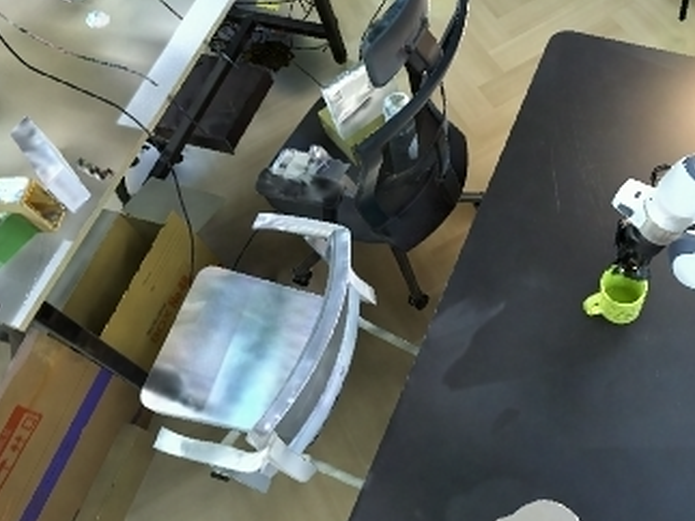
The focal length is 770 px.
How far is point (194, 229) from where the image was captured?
2402 mm

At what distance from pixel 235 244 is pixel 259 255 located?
9.7 centimetres

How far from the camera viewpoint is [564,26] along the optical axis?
9.103ft

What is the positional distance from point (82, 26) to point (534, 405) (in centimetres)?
156.0

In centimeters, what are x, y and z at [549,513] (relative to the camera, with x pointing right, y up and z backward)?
(35.8, -44.0, -138.4)

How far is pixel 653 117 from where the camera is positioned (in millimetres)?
1695

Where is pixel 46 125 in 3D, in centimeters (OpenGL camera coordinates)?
(-74.3, 34.3, -200.8)

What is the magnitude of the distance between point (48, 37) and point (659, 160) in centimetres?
163.5

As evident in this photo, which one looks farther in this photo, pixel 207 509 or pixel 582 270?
pixel 207 509

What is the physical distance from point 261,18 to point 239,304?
1.29 m

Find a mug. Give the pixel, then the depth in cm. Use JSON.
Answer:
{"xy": [625, 306], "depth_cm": 141.6}

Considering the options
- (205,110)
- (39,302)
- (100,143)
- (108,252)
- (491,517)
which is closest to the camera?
(491,517)

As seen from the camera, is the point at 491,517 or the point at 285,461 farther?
the point at 285,461

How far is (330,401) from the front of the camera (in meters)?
1.87

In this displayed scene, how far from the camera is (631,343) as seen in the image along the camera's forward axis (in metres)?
1.49

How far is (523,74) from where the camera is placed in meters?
2.72

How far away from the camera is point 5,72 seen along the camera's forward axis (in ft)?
6.98

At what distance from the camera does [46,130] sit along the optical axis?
200.1cm
